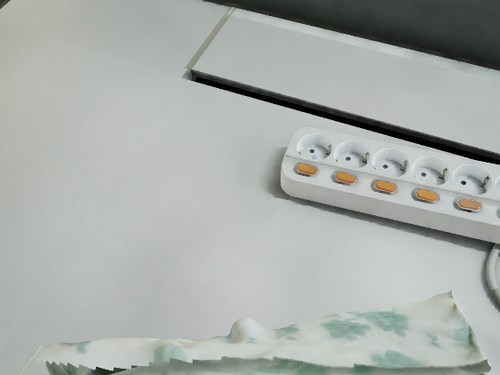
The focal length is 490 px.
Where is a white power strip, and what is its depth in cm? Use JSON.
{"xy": [471, 191], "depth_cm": 51.3}
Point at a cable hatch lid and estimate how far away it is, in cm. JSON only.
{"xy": [257, 51], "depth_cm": 68.4}
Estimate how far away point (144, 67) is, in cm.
66.8
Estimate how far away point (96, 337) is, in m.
0.455
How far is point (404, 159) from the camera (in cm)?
52.6
